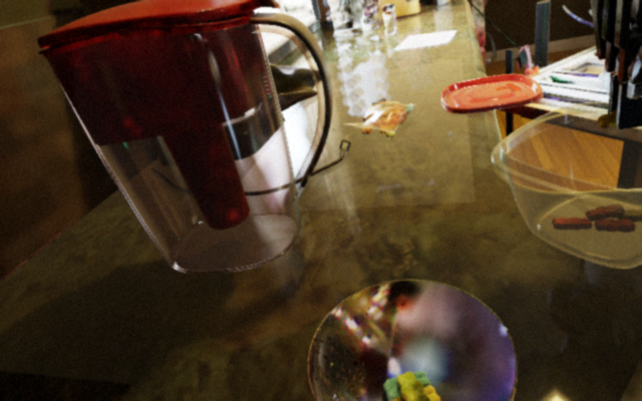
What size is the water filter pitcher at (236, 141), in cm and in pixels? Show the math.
Physical span ≈ 21.6 cm
Opposite edges: (101, 161), (328, 128)
Apparent span = √((328 - 101)² + (161 - 128)²) = 229 px
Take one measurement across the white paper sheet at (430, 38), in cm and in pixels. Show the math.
Physical span ≈ 15.3 cm
Opposite edges: (400, 43), (453, 36)
Apparent span = √((453 - 400)² + (43 - 36)²) = 53 px
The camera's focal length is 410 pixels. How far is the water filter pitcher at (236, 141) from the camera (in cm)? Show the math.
Distance from the camera = focal length × physical span / apparent span = 410 × 21.6 / 229 = 38.7 cm
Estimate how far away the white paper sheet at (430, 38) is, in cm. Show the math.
Distance from the camera = focal length × physical span / apparent span = 410 × 15.3 / 53 = 118.4 cm
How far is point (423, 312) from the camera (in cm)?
29.7
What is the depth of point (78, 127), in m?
0.674
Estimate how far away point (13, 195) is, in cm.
57.0
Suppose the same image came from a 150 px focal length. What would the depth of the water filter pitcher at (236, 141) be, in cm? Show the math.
Distance from the camera = focal length × physical span / apparent span = 150 × 21.6 / 229 = 14.1 cm
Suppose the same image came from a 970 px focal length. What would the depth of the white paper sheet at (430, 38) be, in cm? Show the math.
Distance from the camera = focal length × physical span / apparent span = 970 × 15.3 / 53 = 280.0 cm
